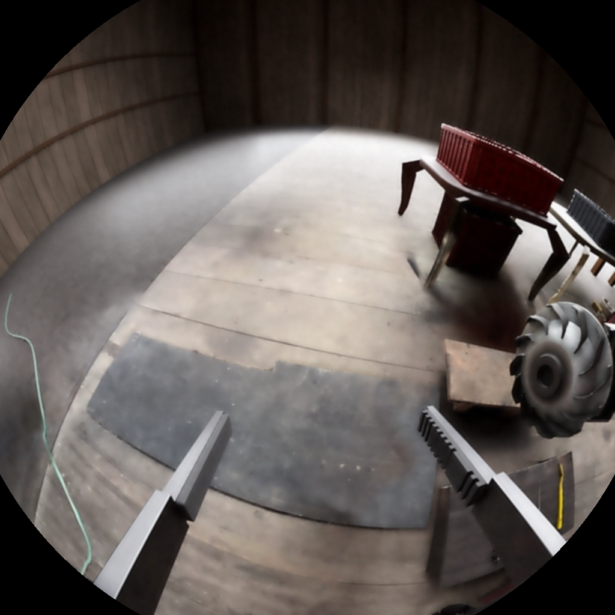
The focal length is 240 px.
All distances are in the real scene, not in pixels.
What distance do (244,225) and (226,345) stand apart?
65.3 centimetres

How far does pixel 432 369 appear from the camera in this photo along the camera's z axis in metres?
0.59

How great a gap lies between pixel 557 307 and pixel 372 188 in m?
1.38

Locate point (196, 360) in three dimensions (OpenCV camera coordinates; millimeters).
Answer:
(-308, 146, 608)

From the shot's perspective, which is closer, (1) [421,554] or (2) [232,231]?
(1) [421,554]

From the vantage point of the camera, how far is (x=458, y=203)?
20.81 inches

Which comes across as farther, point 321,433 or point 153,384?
point 153,384

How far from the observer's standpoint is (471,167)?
0.53 meters

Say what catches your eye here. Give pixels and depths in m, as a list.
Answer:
- low table (456,188): 0.576 m
- grey metal disc (554,345): 0.209 m
- red crate (533,194): 0.500 m

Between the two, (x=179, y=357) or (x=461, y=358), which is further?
(x=179, y=357)

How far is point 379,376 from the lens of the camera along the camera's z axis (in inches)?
23.00

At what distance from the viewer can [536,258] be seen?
0.97 meters

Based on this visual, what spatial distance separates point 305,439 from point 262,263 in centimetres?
62.6

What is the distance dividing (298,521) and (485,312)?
0.87 m

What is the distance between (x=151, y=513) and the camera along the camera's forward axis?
38 mm

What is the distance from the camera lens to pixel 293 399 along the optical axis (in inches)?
21.36

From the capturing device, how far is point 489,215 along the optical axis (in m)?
0.88

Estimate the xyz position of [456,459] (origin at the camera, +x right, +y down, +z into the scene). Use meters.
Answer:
(0.055, 0.056, 0.065)
